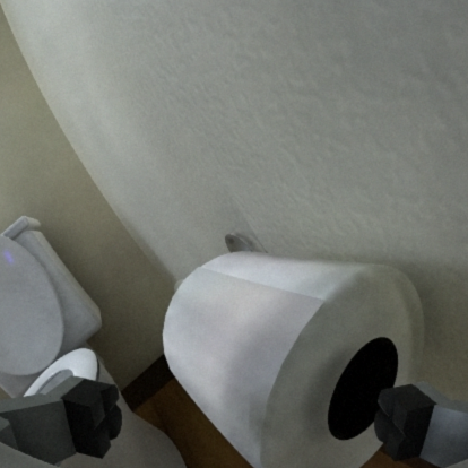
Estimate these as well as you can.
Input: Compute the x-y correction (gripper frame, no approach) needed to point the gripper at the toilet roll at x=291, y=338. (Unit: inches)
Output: You'd move 0.5 in right and 0.9 in up.
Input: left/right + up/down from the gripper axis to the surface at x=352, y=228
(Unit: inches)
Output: It's 2.2 in right and 2.3 in up.
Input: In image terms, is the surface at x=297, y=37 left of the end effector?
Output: No.
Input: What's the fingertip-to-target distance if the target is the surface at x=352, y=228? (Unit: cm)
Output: I'd put it at 11.2 cm.
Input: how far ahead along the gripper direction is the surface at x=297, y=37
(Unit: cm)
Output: 2.2 cm along the approach axis.
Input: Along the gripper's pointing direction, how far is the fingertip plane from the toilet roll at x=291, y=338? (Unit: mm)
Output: Approximately 7 mm.
